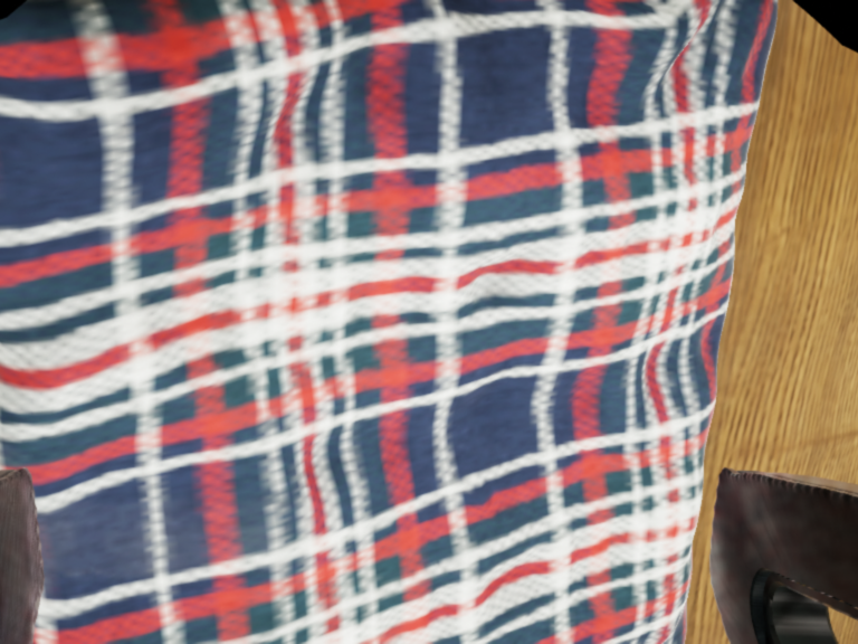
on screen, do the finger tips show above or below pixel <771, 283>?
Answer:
below
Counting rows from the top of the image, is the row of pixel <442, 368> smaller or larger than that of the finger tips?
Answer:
smaller
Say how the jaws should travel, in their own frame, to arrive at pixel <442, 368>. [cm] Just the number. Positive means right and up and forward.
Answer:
+0.8, -1.7, +9.4
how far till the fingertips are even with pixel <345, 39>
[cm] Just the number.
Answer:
7.9
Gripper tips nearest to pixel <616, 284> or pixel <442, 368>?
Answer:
pixel <442, 368>
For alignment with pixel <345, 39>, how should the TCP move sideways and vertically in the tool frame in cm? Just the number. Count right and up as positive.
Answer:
-0.9, +4.8
